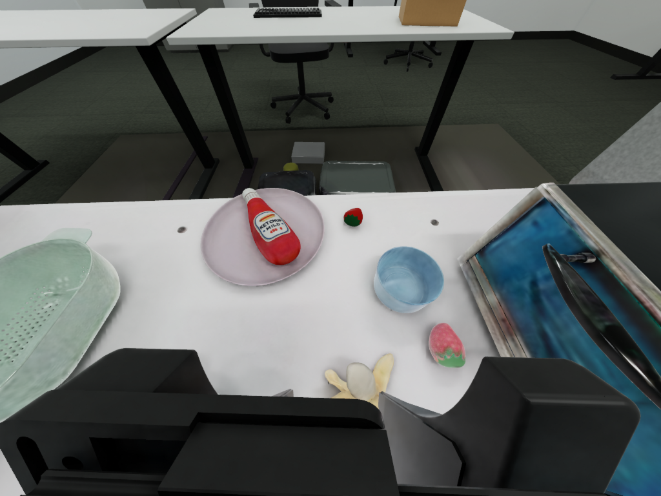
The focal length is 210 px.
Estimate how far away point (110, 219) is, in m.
0.511
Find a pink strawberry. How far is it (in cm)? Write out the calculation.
Position in the image: (441, 347)
Edges: (431, 354), (460, 340)
Size in pixels = √((460 - 431)² + (354 - 340)²) = 32 px
Actual size ≈ 4.7 cm
Distance = focal length × actual size / size in pixels = 210 × 4.7 / 32 = 30.8 cm
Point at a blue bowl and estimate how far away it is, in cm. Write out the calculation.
Position in the image: (422, 283)
Edges: (378, 297), (434, 259)
Size in pixels = √((434 - 378)² + (297 - 259)²) = 68 px
Actual size ≈ 12.0 cm
Distance = focal length × actual size / size in pixels = 210 × 12.0 / 68 = 37.1 cm
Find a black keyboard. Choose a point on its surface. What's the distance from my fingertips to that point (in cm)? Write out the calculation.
Where the fingertips would meet: at (335, 396), depth ≈ 13.6 cm
Black keyboard: at (306, 13), depth ≈ 110.6 cm
Forward = object depth - fingertip depth = 110.6 - 13.6 = 97.0 cm
Right of the fingertips ≈ -13.1 cm
Down from the fingertips ≈ -133.4 cm
Total distance = √(forward² + right² + down²) = √(97.0² + (-13.1)² + (-133.4)²) = 165.5 cm
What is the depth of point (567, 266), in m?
0.206
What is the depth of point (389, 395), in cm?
11.8
